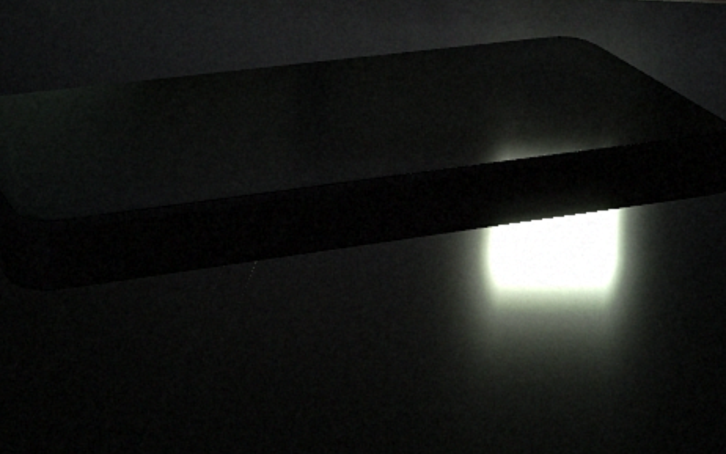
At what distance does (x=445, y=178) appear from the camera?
1.357ft

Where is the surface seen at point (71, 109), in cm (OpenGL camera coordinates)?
(-6.5, 2.6, -44.4)

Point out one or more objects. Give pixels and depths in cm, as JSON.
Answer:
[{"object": "black phone", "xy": [73, 165], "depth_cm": 41.2}]

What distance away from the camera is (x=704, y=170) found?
17.27 inches

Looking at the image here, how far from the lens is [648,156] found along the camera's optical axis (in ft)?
1.416

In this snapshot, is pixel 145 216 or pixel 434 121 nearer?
pixel 145 216

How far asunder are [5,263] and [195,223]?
0.124 ft

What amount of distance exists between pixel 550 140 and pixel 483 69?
0.050 meters

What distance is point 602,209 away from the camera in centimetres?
43.2

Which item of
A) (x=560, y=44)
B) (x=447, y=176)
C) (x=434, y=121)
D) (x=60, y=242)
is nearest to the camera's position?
(x=60, y=242)

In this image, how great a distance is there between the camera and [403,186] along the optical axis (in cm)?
41.0

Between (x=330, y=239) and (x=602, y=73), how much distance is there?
103 mm

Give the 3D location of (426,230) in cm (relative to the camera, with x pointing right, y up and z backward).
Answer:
(1.3, -0.1, -41.6)

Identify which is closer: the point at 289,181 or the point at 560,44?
the point at 289,181

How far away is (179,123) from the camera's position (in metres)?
0.437

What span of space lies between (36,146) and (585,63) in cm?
13.9

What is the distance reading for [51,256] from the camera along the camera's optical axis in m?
0.384

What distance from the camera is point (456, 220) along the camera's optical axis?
1.370 feet
